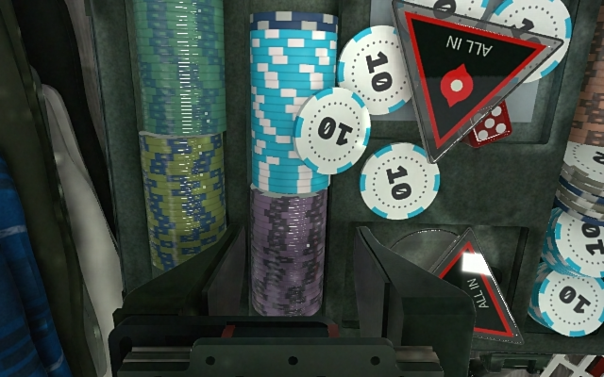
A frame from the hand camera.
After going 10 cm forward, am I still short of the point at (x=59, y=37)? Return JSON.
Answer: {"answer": false}
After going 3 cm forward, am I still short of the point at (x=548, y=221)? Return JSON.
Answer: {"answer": false}
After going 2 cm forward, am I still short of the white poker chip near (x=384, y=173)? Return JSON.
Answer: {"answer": false}
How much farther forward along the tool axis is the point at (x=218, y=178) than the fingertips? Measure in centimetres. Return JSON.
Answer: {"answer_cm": 0.8}
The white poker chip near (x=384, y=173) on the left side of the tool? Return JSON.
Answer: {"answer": false}
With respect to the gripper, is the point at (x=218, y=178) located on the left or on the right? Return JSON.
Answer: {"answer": "left"}
